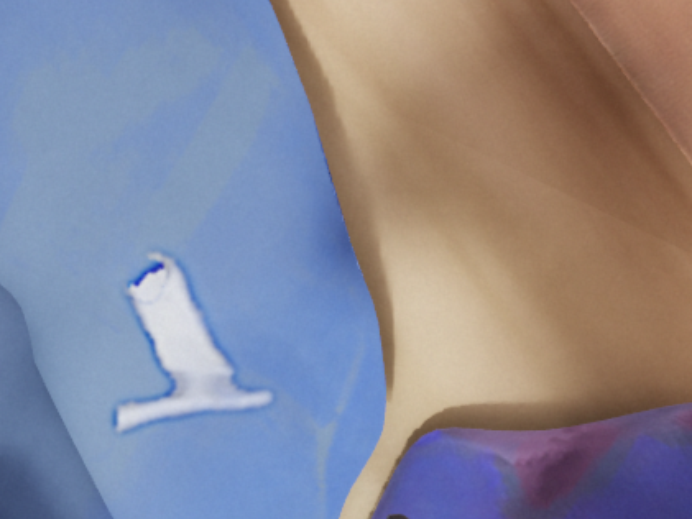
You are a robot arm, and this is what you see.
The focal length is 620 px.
(1) Distance of the point at (x=163, y=396) from camera < 0.5 metres? Yes or no?
Solution: Yes.
(2) Q: distance between the point at (x=71, y=135) and the point at (x=119, y=263)?
Solution: 0.049 metres.
(3) Quick sanity check: the point at (x=145, y=206) more than 0.1 metres out from the camera? Yes or no?
Solution: Yes.
(4) At what distance from the camera does the point at (x=237, y=463) appear?
Solution: 0.248 metres.
(5) Quick one: depth of the point at (x=245, y=125)?
Solution: 0.239 metres.
(6) Can you tell how far the point at (x=35, y=363) is from the camera?
Solution: 0.222 metres.
(7) What is the distance between the camera and the point at (x=119, y=263)?
Solution: 0.225 metres.
